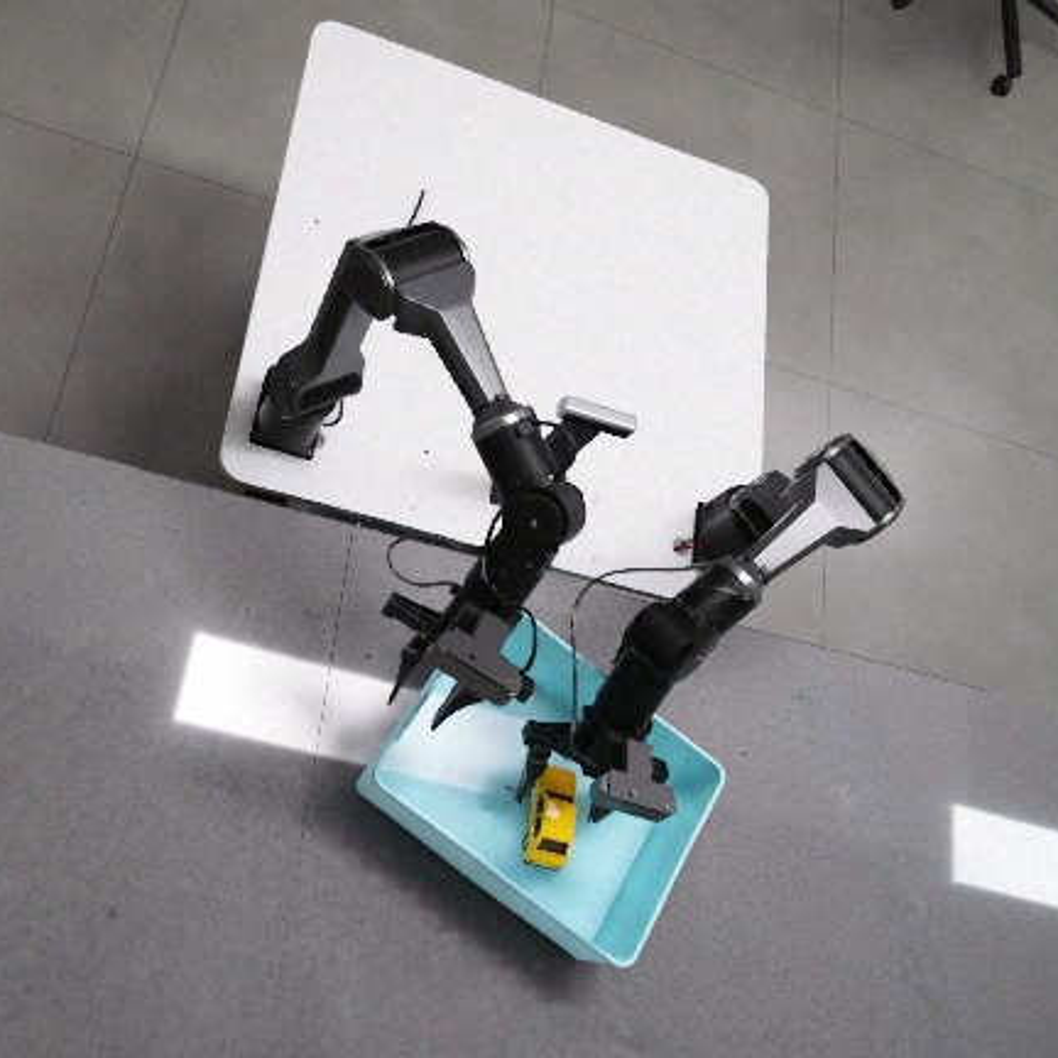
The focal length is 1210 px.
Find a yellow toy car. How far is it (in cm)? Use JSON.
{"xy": [552, 802], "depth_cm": 126.3}
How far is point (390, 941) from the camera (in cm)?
120.2
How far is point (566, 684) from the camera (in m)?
1.31
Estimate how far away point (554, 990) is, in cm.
124.0
